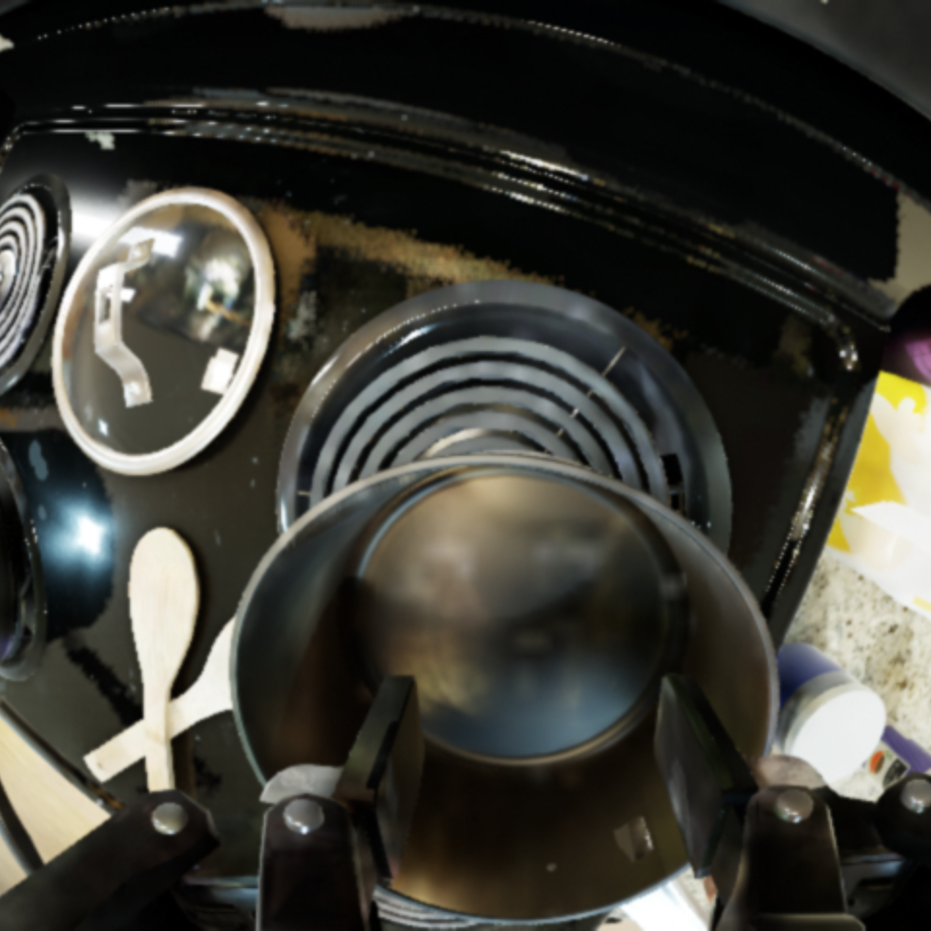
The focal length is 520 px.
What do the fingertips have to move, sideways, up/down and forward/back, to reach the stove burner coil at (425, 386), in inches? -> left 2.0, up 2.7, forward 5.9
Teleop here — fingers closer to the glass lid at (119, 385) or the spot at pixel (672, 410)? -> spot at pixel (672, 410)
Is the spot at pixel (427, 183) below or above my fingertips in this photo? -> Above.
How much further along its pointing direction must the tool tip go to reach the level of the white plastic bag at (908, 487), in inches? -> 5.9
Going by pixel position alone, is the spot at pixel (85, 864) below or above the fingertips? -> Below.
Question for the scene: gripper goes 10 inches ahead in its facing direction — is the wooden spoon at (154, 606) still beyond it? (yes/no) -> No.
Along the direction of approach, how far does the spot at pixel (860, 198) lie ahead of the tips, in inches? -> 3.6
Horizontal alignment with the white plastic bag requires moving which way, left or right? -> right
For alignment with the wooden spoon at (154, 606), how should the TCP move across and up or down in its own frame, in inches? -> left 8.9, down 2.1
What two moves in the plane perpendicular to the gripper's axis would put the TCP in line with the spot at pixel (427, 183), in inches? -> left 2.1, up 7.0
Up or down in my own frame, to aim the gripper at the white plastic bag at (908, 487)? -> up
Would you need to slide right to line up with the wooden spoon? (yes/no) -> No.
